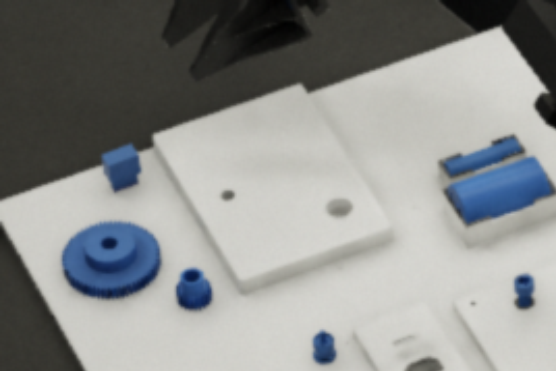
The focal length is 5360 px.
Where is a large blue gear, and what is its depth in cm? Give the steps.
Position in the image: (117, 268)
Edge pixels: (62, 269), (159, 250)
Size in pixels = sqrt((159 - 62)^2 + (269 - 250)^2) = 99 px
Real size: about 6.2 cm
Depth = focal length * real size / size in pixels = 5360 * 6.2 / 99 = 335.7 cm
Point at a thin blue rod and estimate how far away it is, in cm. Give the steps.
Position in the image: (505, 150)
Edge pixels: (448, 171), (520, 145)
Size in pixels = sqrt((520 - 448)^2 + (171 - 145)^2) = 77 px
Real size: about 5.1 cm
Depth = focal length * real size / size in pixels = 5360 * 5.1 / 77 = 355.0 cm
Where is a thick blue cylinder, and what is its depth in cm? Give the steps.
Position in the image: (474, 191)
Edge pixels: (456, 207), (545, 176)
Size in pixels = sqrt((545 - 456)^2 + (207 - 176)^2) = 94 px
Real size: about 6.0 cm
Depth = focal length * real size / size in pixels = 5360 * 6.0 / 94 = 342.1 cm
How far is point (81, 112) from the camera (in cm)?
351.8
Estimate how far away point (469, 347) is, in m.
3.349
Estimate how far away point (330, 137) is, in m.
3.465
